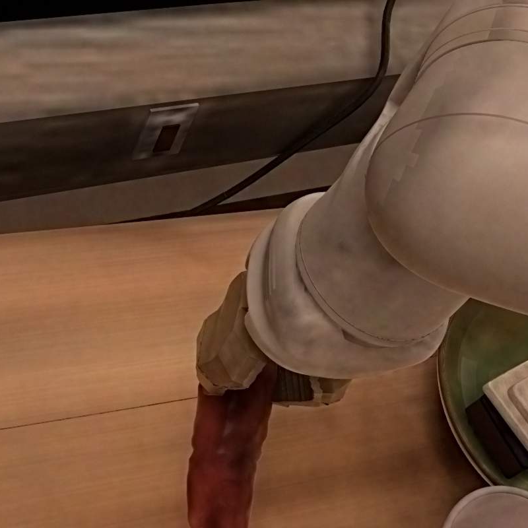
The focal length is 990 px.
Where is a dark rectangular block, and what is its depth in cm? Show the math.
Location: (498, 448)
Opposite edges: (471, 403), (522, 471)
Span in pixels = sqrt((522 - 471)**2 + (471 - 403)**2) = 85 px
Physical span ~ 5.9 cm
Depth = focal length * physical span / span in pixels = 990 * 5.9 / 85 = 68.7 cm
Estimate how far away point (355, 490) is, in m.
0.711
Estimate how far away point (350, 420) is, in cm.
73.7
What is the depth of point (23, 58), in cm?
86.9
